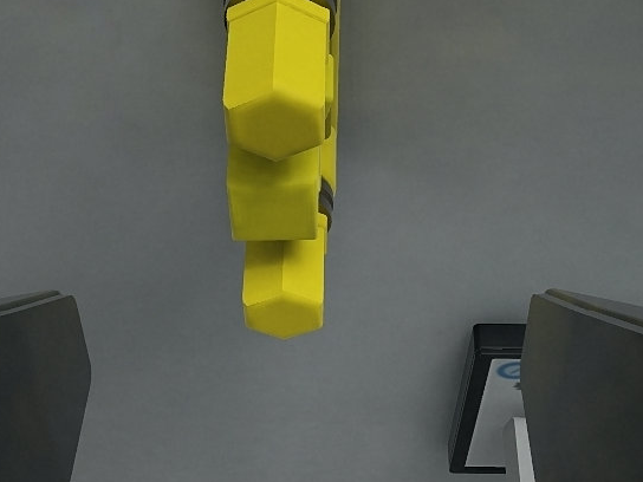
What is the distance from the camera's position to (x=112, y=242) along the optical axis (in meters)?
0.180

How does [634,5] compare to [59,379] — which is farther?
[634,5]

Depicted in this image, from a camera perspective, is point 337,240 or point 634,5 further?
point 337,240

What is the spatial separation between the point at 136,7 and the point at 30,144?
3.2cm

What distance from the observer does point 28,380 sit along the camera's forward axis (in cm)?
8.9

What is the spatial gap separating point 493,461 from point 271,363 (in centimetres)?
5.4

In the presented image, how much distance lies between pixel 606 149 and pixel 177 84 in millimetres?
61

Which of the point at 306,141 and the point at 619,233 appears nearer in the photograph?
the point at 306,141

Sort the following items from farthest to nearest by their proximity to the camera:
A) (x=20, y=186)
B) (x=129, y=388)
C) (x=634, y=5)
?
(x=129, y=388) > (x=20, y=186) > (x=634, y=5)

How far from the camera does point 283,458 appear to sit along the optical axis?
0.245 m

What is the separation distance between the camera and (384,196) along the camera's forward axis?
0.169 meters

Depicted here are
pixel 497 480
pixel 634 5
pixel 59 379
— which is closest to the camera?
pixel 59 379

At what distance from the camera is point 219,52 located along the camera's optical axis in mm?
145

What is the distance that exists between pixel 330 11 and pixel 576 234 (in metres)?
0.079

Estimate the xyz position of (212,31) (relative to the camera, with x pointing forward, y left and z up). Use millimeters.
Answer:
(142, 14, 26)

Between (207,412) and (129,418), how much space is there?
0.054 feet

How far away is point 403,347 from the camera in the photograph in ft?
0.675

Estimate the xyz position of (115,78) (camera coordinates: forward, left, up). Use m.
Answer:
(0.149, 0.027, 0.021)

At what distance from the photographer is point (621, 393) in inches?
2.87

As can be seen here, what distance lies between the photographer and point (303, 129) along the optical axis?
10.5cm

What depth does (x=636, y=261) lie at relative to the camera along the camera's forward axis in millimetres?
182

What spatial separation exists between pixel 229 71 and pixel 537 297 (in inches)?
1.38

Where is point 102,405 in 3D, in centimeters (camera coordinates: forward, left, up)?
(22.6, 4.4, -3.3)
